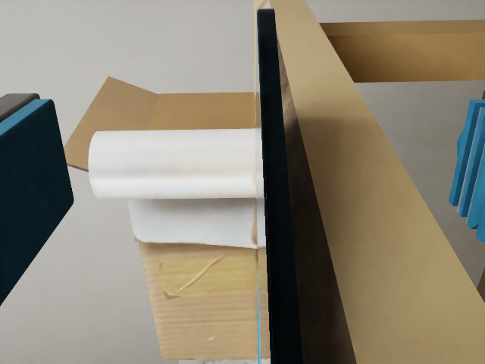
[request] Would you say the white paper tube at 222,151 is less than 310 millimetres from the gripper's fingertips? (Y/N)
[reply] Y
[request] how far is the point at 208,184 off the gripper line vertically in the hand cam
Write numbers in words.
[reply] Ninety-nine millimetres down
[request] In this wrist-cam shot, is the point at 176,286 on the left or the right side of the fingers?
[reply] Left
